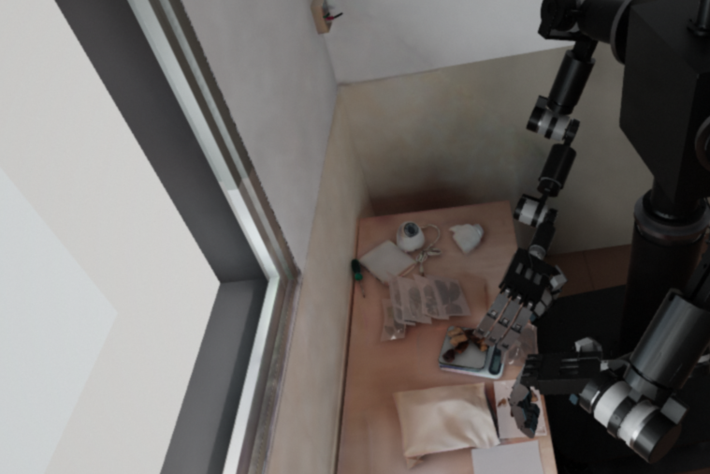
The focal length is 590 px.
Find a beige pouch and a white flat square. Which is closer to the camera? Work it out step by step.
Beige pouch: pixel (470, 421), depth: about 142.0 cm
White flat square: pixel (379, 259), depth: about 191.2 cm
Comparison: 142.0 < 191.2
Answer: beige pouch
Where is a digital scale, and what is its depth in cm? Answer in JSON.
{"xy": [480, 367], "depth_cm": 153.4}
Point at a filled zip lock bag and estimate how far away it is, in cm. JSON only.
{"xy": [448, 288], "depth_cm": 174.0}
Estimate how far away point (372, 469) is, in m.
1.418
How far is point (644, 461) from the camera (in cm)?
171.5
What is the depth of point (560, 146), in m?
1.624
